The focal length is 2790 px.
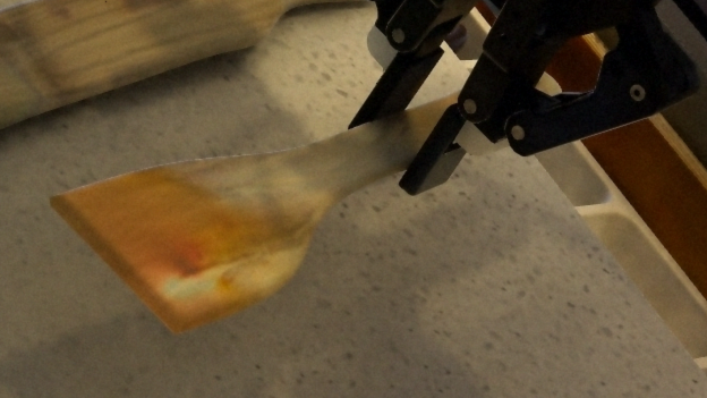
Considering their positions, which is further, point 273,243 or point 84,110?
point 84,110

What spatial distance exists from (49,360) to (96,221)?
4.4 cm

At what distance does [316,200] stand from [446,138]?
5.8cm

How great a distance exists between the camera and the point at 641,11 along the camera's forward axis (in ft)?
2.78

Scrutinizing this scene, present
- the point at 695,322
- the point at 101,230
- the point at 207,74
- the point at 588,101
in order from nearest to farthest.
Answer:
the point at 101,230
the point at 588,101
the point at 207,74
the point at 695,322

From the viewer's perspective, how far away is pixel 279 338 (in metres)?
0.87

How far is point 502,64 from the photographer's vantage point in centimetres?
86.6

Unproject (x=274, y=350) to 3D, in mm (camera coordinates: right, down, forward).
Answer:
(-24, 47, 861)

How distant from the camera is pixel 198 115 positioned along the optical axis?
92.9 centimetres

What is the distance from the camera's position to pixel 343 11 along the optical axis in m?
1.03

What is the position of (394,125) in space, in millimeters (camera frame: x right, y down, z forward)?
(14, -24, 918)

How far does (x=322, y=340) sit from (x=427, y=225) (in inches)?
3.74

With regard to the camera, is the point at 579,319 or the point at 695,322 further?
the point at 695,322

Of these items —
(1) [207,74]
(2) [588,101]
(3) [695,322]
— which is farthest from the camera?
(3) [695,322]

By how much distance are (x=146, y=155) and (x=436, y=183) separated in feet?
0.32

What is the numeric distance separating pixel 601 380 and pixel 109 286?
0.644 ft

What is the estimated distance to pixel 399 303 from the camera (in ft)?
3.01

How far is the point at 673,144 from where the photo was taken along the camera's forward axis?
1.27 m

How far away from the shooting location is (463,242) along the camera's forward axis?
96.4cm

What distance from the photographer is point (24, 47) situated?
884 mm

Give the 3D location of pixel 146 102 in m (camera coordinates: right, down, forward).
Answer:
(-0.068, -0.032, 0.918)
